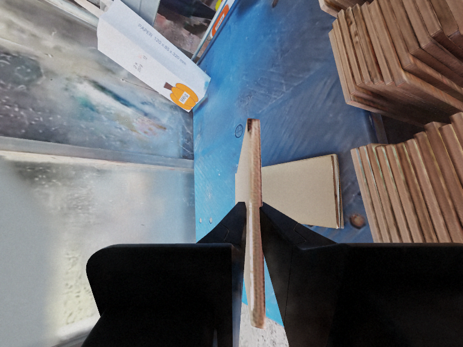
* **the brown wooden strip @ [413, 193] L-R distance from jaws:** right by 6 in
* **fingertip approach distance the brown wooden strip @ [413, 193]:** 2 in
